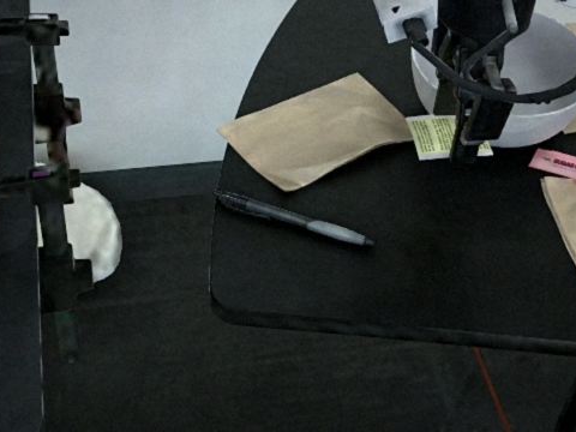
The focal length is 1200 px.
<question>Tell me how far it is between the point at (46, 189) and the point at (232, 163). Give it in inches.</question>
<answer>roughly 7.7 inches</answer>
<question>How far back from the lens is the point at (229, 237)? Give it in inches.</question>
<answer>roughly 39.6 inches</answer>
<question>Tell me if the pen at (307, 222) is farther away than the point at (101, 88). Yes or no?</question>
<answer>no</answer>
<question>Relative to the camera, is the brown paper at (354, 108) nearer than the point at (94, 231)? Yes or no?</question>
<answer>yes</answer>
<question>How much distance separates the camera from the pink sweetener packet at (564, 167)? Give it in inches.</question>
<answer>roughly 42.9 inches</answer>
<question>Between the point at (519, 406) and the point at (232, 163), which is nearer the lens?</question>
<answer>the point at (232, 163)</answer>
